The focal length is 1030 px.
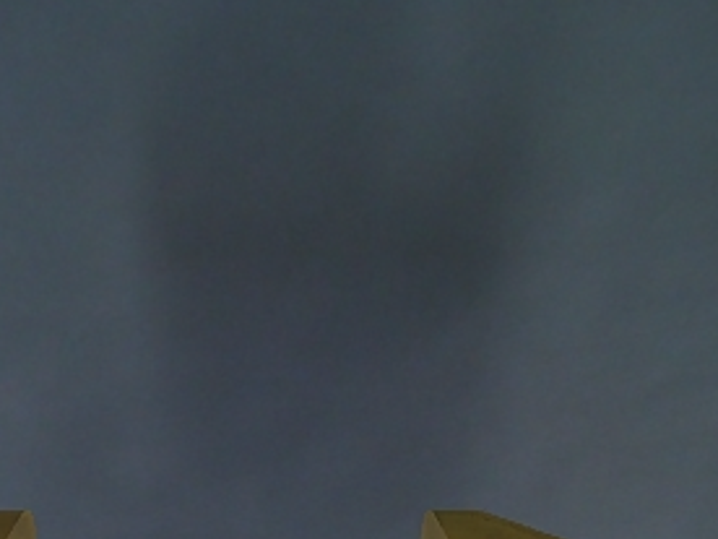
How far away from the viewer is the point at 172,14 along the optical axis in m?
0.13

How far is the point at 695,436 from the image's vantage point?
20.6cm

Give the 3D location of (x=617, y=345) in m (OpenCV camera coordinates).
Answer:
(0.045, 0.013, 0.187)

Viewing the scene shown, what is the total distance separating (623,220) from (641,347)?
0.094 ft

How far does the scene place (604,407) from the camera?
0.641ft

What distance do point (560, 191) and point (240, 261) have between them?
0.05 meters

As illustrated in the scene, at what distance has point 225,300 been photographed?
16.2cm

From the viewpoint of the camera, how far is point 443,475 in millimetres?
196

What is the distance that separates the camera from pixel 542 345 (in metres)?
0.18

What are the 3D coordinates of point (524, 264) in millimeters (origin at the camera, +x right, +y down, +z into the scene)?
(26, -1, 172)

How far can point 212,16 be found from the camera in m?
0.14

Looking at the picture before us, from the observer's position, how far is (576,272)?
0.575 feet

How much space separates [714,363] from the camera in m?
0.20

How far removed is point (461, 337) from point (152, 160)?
0.06 meters

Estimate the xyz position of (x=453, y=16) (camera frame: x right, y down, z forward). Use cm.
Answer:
(1.3, -3.5, 14.4)
